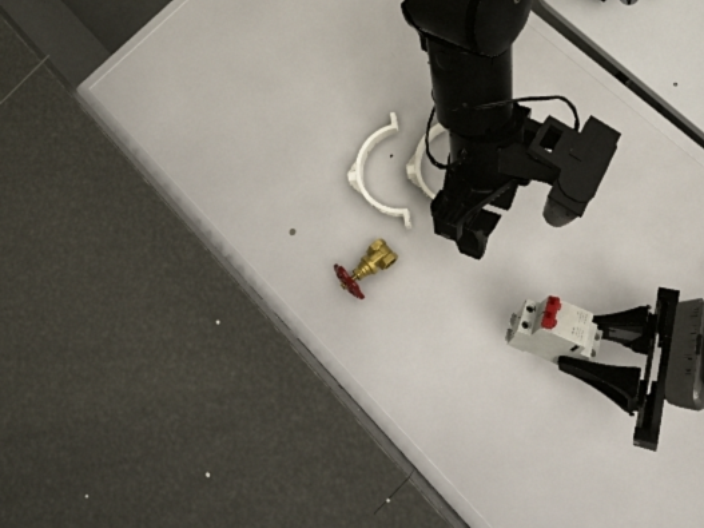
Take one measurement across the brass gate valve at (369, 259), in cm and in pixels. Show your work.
Actual span ≈ 7.2 cm
Edges: (342, 288), (385, 244)
Span in the image = √((385 − 342)² + (288 − 244)²) = 62 px
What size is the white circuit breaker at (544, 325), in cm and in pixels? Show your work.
Actual span ≈ 8.6 cm
Edges: (513, 313), (599, 347)
Span in the image = √((599 − 513)² + (347 − 313)²) = 92 px
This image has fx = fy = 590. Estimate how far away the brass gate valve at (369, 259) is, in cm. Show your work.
Distance from the camera = focal length × actual span ÷ span in the image = 590 × 7.2 ÷ 62 = 68.5 cm
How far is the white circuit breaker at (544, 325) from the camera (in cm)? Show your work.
Distance from the camera = focal length × actual span ÷ span in the image = 590 × 8.6 ÷ 92 = 55.2 cm
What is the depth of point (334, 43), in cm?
80.0
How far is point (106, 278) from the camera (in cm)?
65.6
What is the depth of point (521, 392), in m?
0.677
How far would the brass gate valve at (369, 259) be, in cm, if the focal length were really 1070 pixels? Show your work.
Distance from the camera = focal length × actual span ÷ span in the image = 1070 × 7.2 ÷ 62 = 124.3 cm
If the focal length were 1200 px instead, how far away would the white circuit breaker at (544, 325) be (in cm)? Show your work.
Distance from the camera = focal length × actual span ÷ span in the image = 1200 × 8.6 ÷ 92 = 112.2 cm
